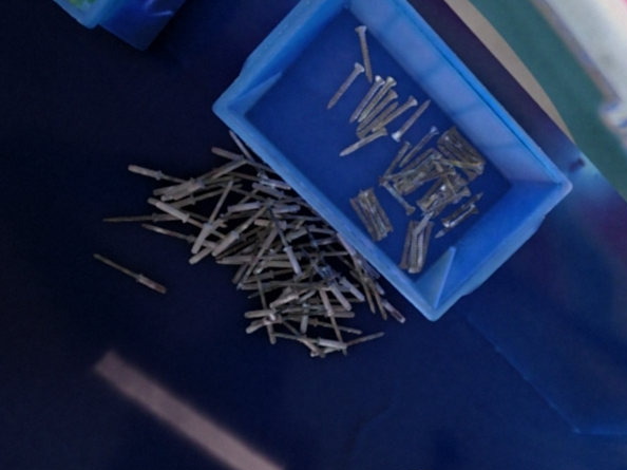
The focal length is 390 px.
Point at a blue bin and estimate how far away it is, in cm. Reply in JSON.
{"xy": [289, 62], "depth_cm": 21.5}
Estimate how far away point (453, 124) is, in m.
0.23
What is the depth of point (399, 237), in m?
0.24
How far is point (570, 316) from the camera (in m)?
0.25
